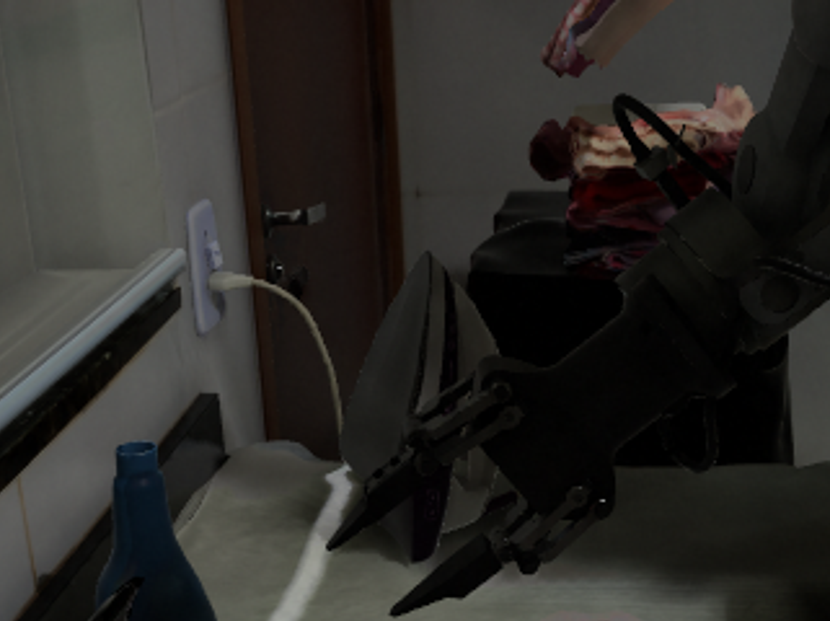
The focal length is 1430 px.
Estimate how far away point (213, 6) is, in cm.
141.0
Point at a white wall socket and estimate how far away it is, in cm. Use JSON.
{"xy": [200, 272], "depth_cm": 135.5}
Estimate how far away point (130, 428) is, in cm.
119.0
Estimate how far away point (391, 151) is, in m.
2.385
